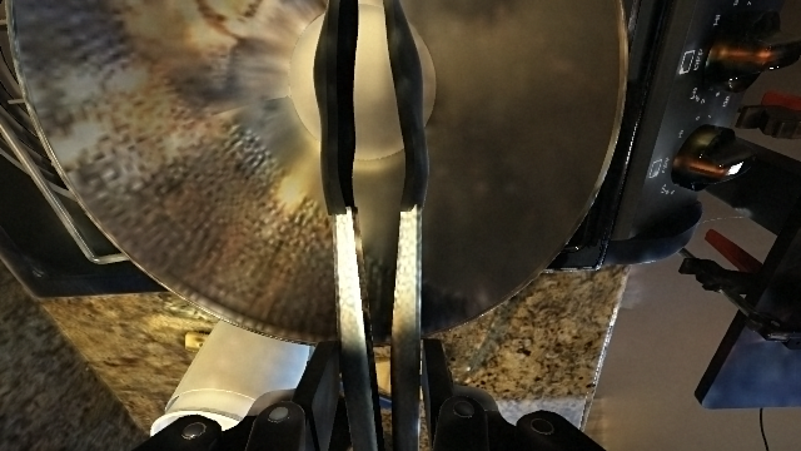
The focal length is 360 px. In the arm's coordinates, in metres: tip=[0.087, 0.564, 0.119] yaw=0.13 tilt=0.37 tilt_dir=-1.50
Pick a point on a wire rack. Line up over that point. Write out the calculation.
Wire rack: pixel (6, 135)
Where the gripper would land: (393, 213)
Gap right in the image ~ -0.258 m
Gap up in the image ~ 0.043 m
Image right, in the arm's axes = (cos(yaw), sin(yaw)) = (cos(0.13), sin(0.13)) = (0.992, 0.130)
Image up, in the arm's axes = (-sin(yaw), cos(yaw)) = (-0.130, 0.992)
Move = gap right * image right + gap up * image up = -0.258 * (0.992, 0.130) + 0.043 * (-0.130, 0.992) = (-0.262, 0.009) m
Target = tip + move = (0.087, 0.564) + (-0.262, 0.009) = (-0.175, 0.573) m
Length of the move = sqrt((-0.262)**2 + 0.009**2) = 0.262 m
Lined up before moving (within 0.02 m)? 0.262 >= 0.02, so no
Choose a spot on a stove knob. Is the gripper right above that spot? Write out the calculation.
Stove knob: pixel (692, 168)
Where the gripper would land: (393, 213)
Gap right in the image ~ 0.223 m
Gap up in the image ~ 0.014 m
Image right, in the arm's axes = (cos(yaw), sin(yaw)) = (cos(0.13), sin(0.13)) = (0.992, 0.130)
Image up, in the arm's axes = (-sin(yaw), cos(yaw)) = (-0.130, 0.992)
Move = gap right * image right + gap up * image up = 0.223 * (0.992, 0.130) + 0.014 * (-0.130, 0.992) = (0.219, 0.043) m
Target = tip + move = (0.087, 0.564) + (0.219, 0.043) = (0.306, 0.607) m
Length of the move = sqrt(0.219**2 + 0.043**2) = 0.223 m
Lined up (within 0.02 m)? 0.223 >= 0.02, so no
